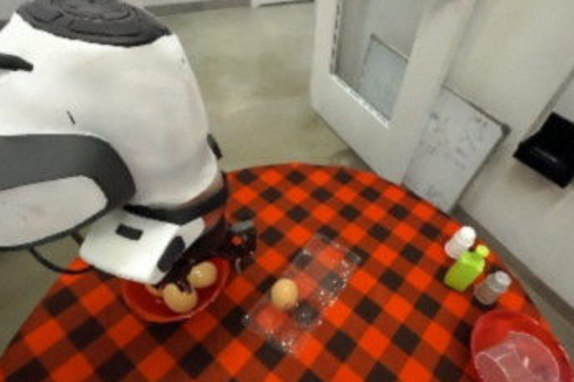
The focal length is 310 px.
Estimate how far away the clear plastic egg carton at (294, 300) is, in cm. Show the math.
True span ≈ 21.7 cm
Edges: (267, 342), (334, 241)
Apparent span = sqrt((334 - 267)^2 + (342 - 241)^2) = 121 px
Distance = focal length * true span / apparent span = 310 * 21.7 / 121 = 55.6 cm
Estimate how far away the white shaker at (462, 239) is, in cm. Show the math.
True span ≈ 7.7 cm
Edges: (449, 256), (472, 228)
Apparent span = sqrt((472 - 449)^2 + (256 - 228)^2) = 36 px
Distance = focal length * true span / apparent span = 310 * 7.7 / 36 = 66.3 cm
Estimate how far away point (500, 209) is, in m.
1.462
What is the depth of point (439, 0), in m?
1.135
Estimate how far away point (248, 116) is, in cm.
208.6
